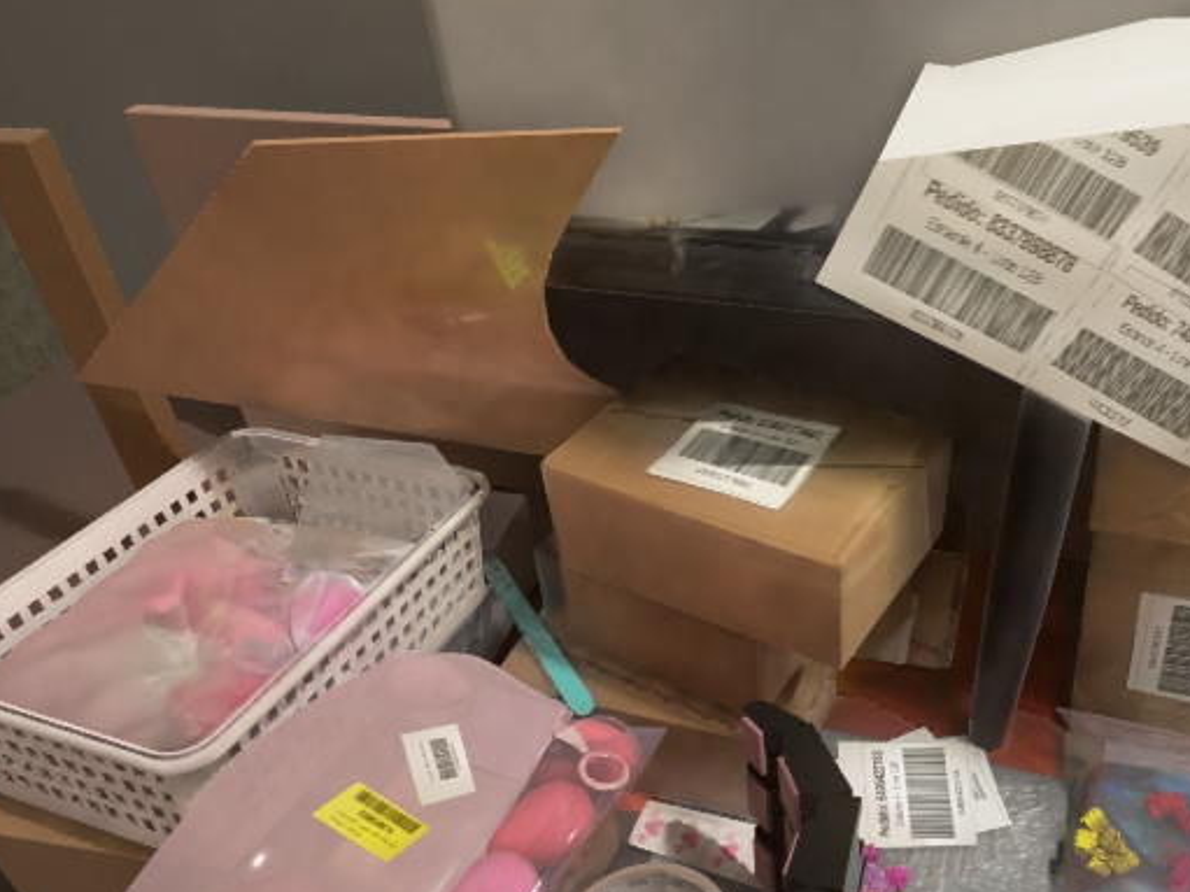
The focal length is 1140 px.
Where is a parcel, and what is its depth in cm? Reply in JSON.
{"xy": [657, 515], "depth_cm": 54.2}
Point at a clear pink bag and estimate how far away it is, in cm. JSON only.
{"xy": [357, 804], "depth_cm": 49.6}
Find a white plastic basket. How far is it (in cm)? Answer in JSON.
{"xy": [238, 457], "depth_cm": 71.5}
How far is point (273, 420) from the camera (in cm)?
93.7
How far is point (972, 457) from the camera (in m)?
0.78
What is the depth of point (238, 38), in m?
0.87
